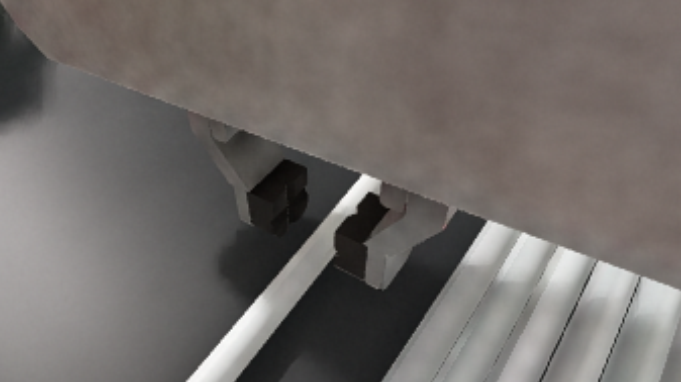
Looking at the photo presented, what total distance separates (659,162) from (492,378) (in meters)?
0.076

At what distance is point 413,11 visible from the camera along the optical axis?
0.067 metres

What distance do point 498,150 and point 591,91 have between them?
13mm

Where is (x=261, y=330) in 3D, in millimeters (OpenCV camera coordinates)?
(-24, 39, 125)

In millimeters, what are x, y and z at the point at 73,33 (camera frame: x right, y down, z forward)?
(-72, -42, 110)

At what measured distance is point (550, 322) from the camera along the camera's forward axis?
134mm

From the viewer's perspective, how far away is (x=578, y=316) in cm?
13.9

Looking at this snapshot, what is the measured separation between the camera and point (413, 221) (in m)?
0.102

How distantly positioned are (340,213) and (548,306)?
61mm

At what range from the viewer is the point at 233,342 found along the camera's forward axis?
120mm

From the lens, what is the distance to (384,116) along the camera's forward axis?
0.079 m

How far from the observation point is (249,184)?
0.428ft

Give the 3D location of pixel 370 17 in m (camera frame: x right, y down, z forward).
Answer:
(0.002, -0.024, 0.070)

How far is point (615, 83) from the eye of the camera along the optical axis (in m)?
0.062

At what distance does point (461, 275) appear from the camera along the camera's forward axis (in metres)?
0.143
